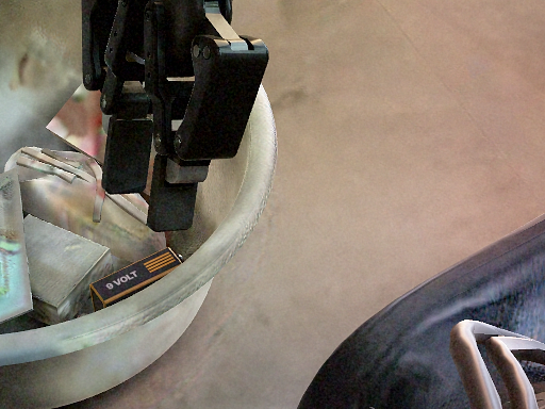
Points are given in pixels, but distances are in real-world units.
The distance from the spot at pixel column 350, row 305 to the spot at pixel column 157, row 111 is 15.9 cm.
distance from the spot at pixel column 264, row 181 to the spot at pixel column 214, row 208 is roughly 9.2 cm
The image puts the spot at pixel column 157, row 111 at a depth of 73.8 cm.
